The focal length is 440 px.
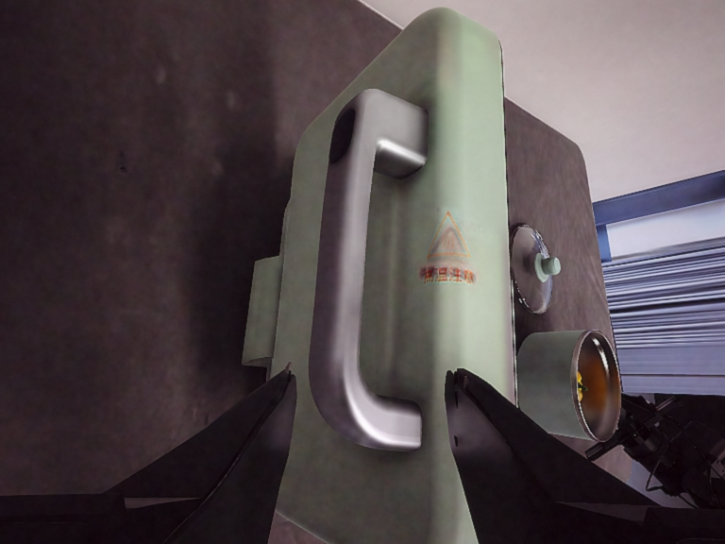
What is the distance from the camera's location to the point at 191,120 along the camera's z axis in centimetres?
36.3

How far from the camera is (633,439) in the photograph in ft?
2.308

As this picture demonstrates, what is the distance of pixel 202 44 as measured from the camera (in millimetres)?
381

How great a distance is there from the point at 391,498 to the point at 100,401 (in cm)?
22.2

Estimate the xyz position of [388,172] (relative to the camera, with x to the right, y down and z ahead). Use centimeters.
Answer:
(1.1, -4.3, 19.0)

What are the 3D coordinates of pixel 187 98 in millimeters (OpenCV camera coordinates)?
(-146, -144, 363)

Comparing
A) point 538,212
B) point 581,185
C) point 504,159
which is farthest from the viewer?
point 581,185

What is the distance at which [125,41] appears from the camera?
1.097 ft

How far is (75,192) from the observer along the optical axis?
0.969 ft

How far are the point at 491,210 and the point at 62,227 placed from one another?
0.272 metres

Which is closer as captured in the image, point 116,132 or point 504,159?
point 504,159

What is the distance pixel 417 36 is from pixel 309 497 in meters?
0.227

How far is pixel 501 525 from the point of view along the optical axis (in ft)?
0.276

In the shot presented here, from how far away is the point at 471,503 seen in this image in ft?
0.323

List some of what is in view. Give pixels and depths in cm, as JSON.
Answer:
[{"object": "clear lid", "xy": [535, 258], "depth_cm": 73.5}]

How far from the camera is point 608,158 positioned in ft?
3.945

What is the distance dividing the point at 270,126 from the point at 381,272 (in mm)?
282

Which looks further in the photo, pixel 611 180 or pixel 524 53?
pixel 611 180
